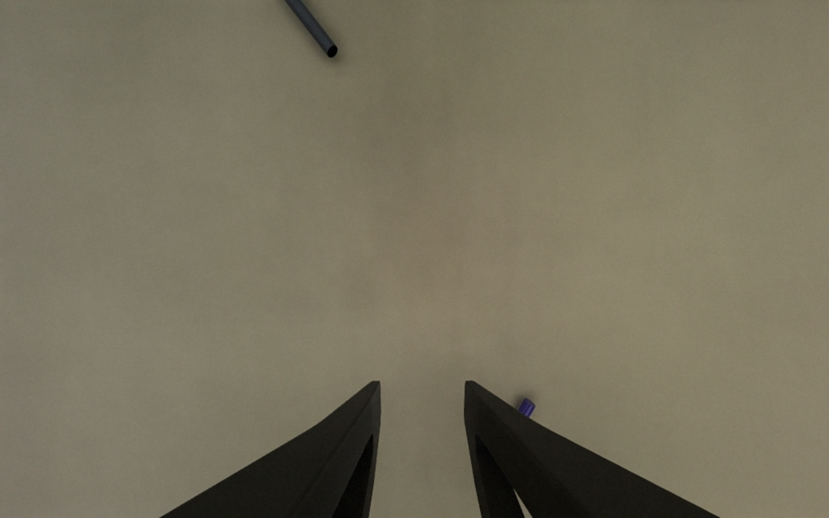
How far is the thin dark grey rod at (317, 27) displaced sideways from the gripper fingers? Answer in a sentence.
With respect to the gripper tips, the lateral displacement of the thin dark grey rod at (317, 27) is 42 mm left.
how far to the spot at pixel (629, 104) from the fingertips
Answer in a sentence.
Measured at the fingertips, my distance to the spot at pixel (629, 104) is 150 mm.
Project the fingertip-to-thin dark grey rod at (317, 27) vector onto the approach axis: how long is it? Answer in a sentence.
Along the gripper's pointing direction, the thin dark grey rod at (317, 27) lies ahead of the fingertips by 39 mm.
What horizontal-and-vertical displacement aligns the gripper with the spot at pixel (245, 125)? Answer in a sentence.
To aim the arm at the spot at pixel (245, 125), jog it 79 mm left and 101 mm up.
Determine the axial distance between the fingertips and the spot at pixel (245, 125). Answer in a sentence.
For the fingertips to be even with the spot at pixel (245, 125), the arm must advance 45 mm.
